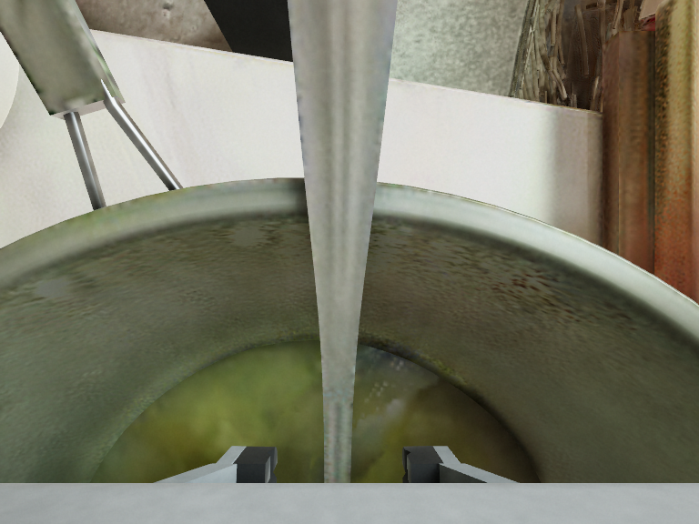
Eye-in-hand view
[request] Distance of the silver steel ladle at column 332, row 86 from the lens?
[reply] 7.7 cm
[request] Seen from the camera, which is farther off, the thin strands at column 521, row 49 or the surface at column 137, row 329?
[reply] the thin strands at column 521, row 49
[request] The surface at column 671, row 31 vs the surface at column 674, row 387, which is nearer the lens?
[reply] the surface at column 674, row 387
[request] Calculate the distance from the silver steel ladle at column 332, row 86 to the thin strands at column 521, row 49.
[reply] 96.7 cm
